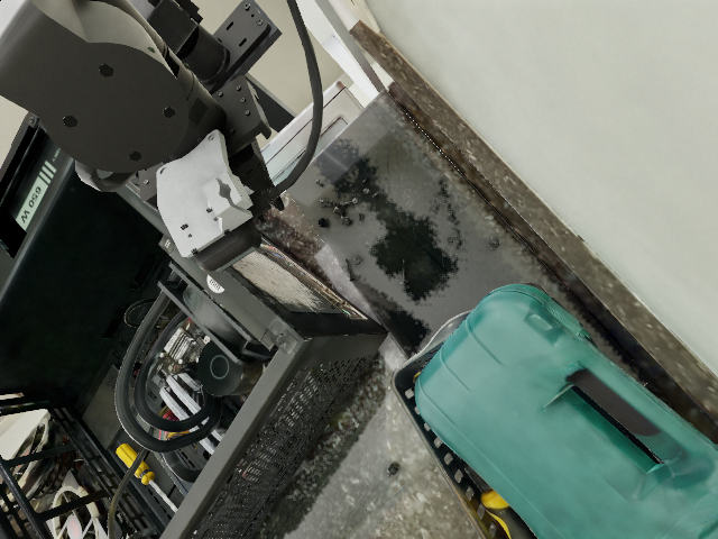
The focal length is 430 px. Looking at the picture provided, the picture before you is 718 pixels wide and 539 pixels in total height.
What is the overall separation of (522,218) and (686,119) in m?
0.236

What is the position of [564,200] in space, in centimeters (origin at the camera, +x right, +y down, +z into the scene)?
(13.9, -4.7, 29.0)

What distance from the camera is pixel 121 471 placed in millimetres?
623

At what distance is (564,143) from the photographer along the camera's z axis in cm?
21.0

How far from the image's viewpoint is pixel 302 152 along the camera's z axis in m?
0.662

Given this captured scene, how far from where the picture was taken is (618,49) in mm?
120

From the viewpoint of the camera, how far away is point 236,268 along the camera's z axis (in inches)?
14.47

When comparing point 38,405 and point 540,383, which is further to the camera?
point 38,405

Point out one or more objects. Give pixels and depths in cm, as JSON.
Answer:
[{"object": "teal tool case", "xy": [531, 372], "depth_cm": 30.6}]

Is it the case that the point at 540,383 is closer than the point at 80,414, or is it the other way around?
the point at 540,383

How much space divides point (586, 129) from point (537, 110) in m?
0.038

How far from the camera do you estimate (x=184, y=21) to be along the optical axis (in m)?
0.514

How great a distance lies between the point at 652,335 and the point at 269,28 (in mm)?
591

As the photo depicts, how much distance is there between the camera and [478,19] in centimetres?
18.9

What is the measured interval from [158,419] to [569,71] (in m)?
0.431

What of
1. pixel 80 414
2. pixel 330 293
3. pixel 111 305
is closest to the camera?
pixel 330 293

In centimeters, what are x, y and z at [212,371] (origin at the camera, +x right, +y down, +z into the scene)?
(-16.7, 11.6, 49.1)

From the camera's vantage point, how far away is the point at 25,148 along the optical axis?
1.641ft
